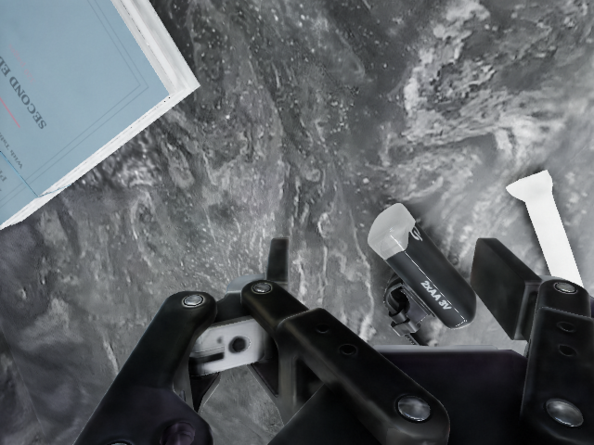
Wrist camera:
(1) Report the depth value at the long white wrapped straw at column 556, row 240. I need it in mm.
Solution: About 235 millimetres.
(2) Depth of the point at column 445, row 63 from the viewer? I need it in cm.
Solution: About 23.0 centimetres.
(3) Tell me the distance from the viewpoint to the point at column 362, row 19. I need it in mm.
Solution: About 235 millimetres.
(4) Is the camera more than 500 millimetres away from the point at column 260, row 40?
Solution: No.
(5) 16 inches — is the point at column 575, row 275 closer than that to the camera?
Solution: Yes.
